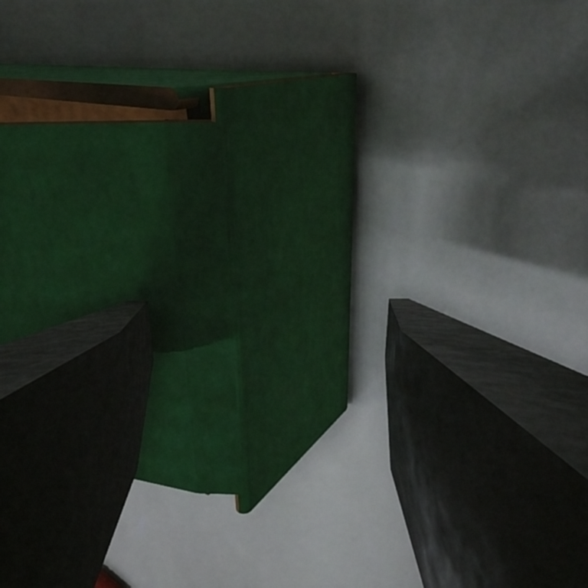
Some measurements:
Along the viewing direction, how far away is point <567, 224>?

About 77 millimetres.

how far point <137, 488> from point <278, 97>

About 140 millimetres.

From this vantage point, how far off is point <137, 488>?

About 176 millimetres.

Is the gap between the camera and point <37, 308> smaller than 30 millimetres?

Nope.

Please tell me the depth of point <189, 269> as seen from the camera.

About 71 millimetres.

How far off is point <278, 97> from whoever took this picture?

About 72 millimetres.

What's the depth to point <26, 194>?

About 73 millimetres.

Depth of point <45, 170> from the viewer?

About 71 millimetres.

